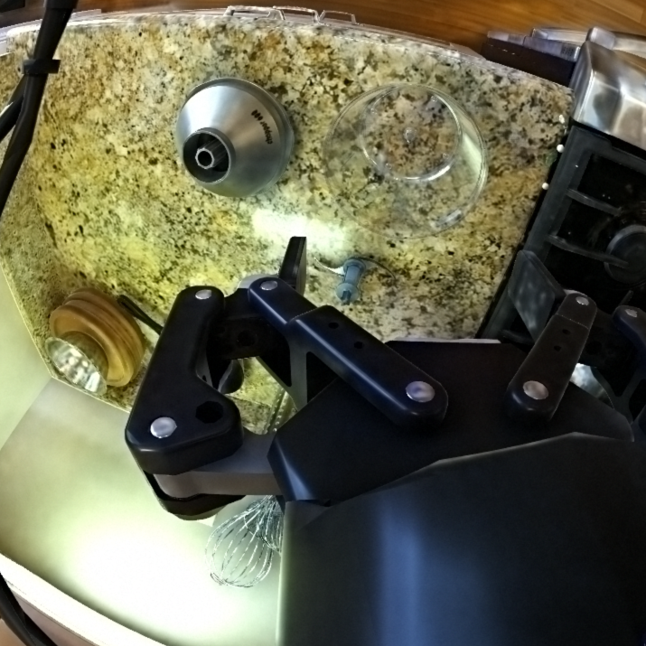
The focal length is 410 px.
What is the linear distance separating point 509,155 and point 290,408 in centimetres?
44.0

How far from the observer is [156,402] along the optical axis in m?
0.08

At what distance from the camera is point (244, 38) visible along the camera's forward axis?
341 mm

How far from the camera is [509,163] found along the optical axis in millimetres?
367

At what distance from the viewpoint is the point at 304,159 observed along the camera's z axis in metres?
0.42

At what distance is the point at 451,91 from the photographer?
1.097 feet

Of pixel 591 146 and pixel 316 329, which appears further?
pixel 591 146

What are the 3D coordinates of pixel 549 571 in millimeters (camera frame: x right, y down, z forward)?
(21, 25, 31)

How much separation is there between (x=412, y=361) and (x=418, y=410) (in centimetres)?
2.3

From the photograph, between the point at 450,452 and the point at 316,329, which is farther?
the point at 316,329

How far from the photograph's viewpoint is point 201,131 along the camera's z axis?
33.7 centimetres

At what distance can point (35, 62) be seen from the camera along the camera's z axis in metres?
0.05

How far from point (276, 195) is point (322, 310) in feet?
1.29

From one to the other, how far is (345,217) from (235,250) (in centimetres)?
16.3

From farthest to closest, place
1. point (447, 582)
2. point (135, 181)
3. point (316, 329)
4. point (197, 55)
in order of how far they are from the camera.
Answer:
point (135, 181)
point (197, 55)
point (316, 329)
point (447, 582)

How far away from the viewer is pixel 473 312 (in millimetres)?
507

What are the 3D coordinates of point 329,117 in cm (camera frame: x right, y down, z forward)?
(0.4, -21.1, 38.3)
